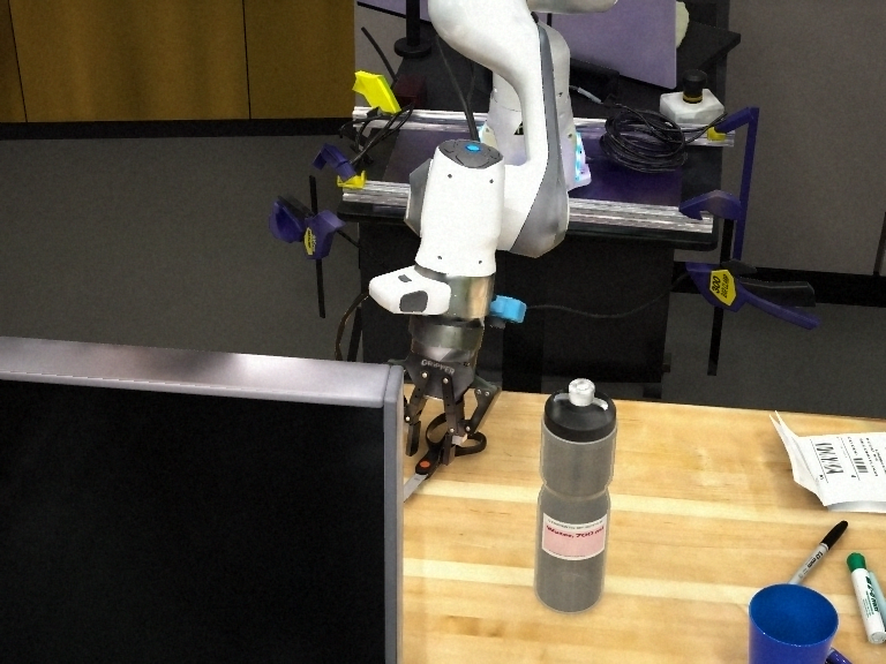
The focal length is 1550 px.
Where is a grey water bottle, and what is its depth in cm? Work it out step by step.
Position in the image: (576, 467)
Edge pixels: (536, 511), (610, 517)
Span in pixels = √((610 − 536)² + (517 − 511)²) = 74 px
Actual span ≈ 7.2 cm
Distance = focal length × actual span / span in pixels = 1550 × 7.2 / 74 = 150.8 cm
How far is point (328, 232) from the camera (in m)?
2.389
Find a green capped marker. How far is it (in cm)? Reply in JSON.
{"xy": [873, 629], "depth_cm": 152.8}
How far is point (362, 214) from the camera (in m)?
2.343
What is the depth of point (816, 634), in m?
1.474
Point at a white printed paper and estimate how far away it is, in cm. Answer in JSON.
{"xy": [854, 465], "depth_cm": 174.8}
